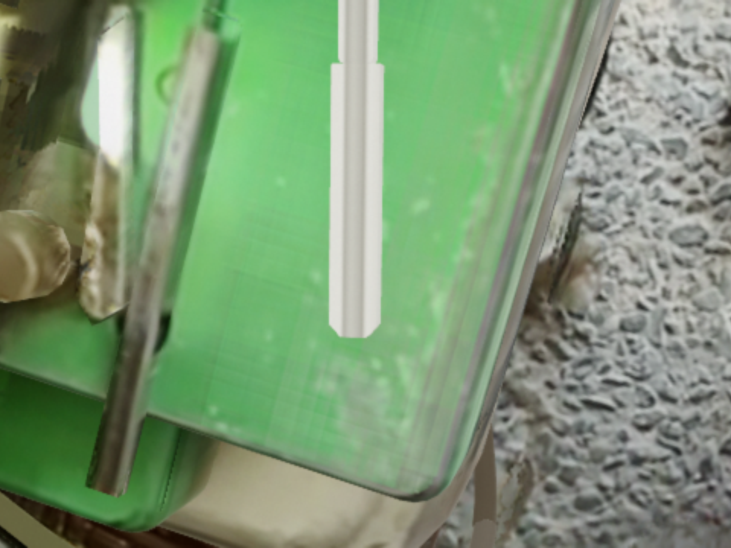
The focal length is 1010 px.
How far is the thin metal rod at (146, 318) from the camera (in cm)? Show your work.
Actual size ~ 7.9 cm
Edges: (103, 492), (222, 18)
Apparent size = sqrt((222 - 103)**2 + (492 - 18)**2) = 489 px
Distance from the camera = focal length * actual size / apparent size = 1010 * 7.9 / 489 = 16.3 cm
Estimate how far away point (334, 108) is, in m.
0.154
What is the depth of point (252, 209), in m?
0.161
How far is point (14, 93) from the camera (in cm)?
15.0
